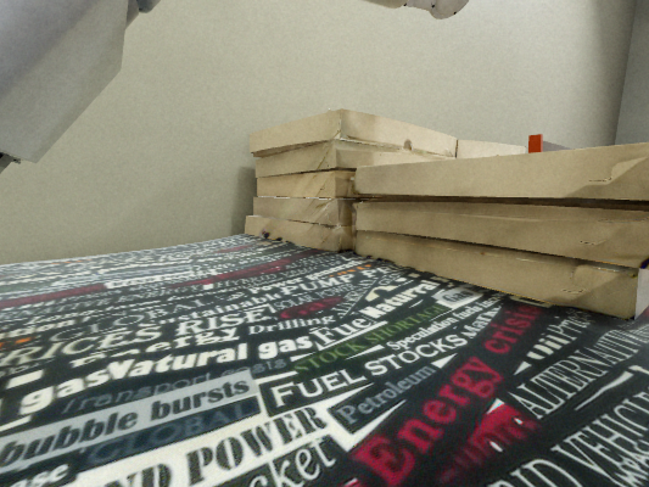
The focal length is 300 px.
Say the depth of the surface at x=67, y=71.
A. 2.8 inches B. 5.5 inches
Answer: B. 5.5 inches
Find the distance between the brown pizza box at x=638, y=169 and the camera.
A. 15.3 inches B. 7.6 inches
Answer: B. 7.6 inches
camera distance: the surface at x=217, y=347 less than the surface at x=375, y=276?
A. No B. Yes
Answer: B. Yes
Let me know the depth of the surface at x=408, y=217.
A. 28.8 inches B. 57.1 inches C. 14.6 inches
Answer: C. 14.6 inches
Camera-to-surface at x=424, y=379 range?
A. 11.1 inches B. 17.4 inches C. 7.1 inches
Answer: C. 7.1 inches
